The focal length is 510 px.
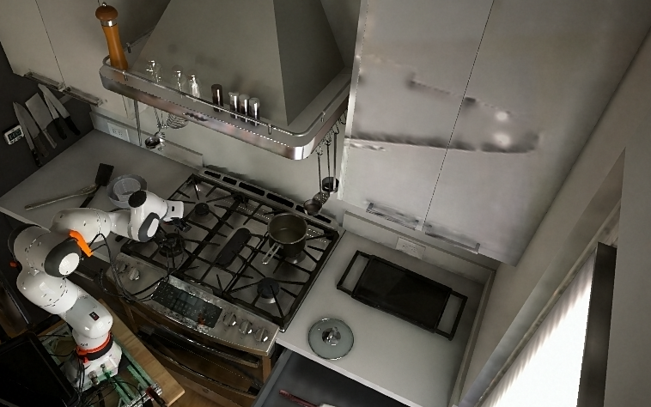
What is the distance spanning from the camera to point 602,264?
942 millimetres

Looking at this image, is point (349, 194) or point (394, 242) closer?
point (349, 194)

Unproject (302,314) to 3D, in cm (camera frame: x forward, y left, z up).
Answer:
(203.4, 9.0, -43.9)

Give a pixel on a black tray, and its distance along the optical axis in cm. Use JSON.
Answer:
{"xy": [383, 288], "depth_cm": 213.3}

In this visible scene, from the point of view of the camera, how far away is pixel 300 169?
2256 mm

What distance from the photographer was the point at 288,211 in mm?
2365

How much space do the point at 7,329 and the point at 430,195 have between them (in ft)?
8.084

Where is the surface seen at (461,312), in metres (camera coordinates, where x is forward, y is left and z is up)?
(2.060, -0.545, -0.438)

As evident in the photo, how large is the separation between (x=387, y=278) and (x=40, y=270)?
128.6cm

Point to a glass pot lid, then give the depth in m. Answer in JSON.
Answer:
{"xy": [337, 336], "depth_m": 1.950}

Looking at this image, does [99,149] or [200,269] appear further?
[99,149]

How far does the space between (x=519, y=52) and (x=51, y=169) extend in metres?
2.200

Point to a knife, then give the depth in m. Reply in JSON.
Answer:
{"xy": [65, 116], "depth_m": 2.489}

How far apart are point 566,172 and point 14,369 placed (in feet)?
6.229

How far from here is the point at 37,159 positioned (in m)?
2.423

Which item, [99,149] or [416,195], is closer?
[416,195]

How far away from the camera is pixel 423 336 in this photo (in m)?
2.008

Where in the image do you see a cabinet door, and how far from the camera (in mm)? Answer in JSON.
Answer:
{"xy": [479, 197], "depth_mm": 1516}

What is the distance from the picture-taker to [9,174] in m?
2.340

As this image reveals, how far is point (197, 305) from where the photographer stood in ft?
6.611

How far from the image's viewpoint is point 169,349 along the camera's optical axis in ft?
7.976
